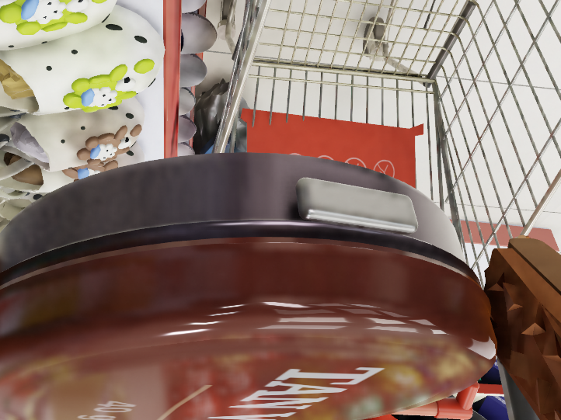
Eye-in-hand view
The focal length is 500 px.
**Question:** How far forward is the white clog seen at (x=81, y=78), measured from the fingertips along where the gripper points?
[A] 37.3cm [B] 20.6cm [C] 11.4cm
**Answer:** [A]

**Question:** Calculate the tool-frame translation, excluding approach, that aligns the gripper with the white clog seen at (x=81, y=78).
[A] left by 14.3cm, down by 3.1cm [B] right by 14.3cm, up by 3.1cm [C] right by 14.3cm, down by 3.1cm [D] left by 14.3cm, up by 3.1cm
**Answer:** [A]

